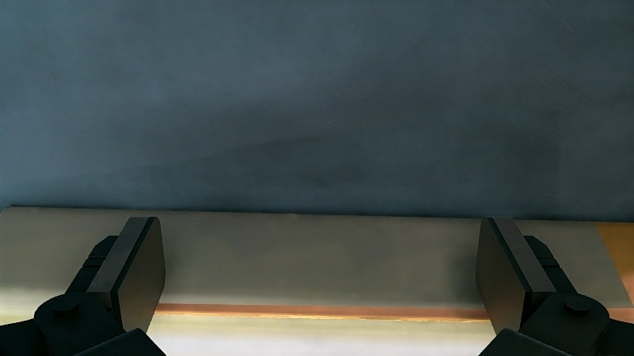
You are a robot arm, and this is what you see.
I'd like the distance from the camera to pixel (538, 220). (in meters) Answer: 0.19 meters
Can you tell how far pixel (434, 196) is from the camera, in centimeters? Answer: 19 centimeters
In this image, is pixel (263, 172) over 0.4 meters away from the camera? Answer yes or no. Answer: no
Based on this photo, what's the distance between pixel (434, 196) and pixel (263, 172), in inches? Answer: 2 inches
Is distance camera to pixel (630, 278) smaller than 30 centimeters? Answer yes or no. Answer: yes
